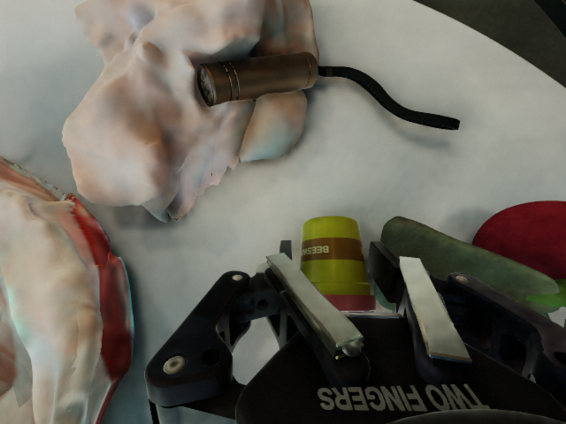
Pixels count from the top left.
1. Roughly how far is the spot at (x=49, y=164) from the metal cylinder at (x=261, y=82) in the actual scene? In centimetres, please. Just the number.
17.8
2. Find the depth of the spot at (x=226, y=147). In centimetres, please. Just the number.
18.9
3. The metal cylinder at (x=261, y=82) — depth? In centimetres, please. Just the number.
16.9
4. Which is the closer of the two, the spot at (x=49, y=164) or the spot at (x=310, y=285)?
spot at (x=310, y=285)
